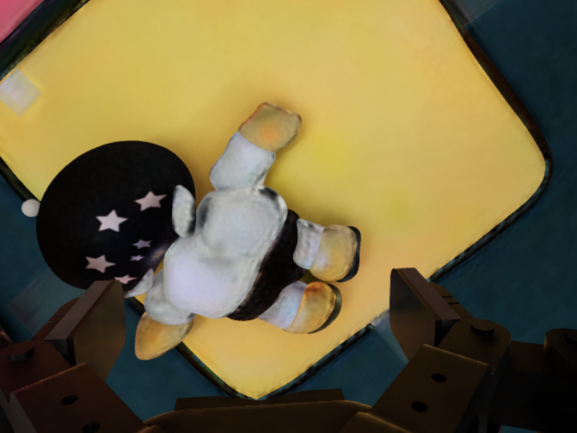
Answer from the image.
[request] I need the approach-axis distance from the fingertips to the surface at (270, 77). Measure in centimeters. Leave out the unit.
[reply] 16.1
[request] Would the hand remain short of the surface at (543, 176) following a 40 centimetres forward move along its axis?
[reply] No.
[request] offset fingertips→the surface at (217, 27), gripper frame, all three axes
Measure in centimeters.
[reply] left 2.4, up 10.7, forward 16.1
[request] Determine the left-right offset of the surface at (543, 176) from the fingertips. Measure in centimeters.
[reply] right 20.2
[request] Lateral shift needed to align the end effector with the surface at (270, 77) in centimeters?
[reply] right 0.9
